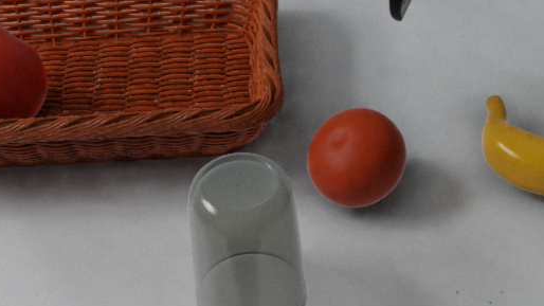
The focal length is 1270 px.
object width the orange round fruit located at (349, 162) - 6.4 cm.
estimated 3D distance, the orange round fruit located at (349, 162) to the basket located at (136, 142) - 14.2 cm.
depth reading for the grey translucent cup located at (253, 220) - 69.2 cm.
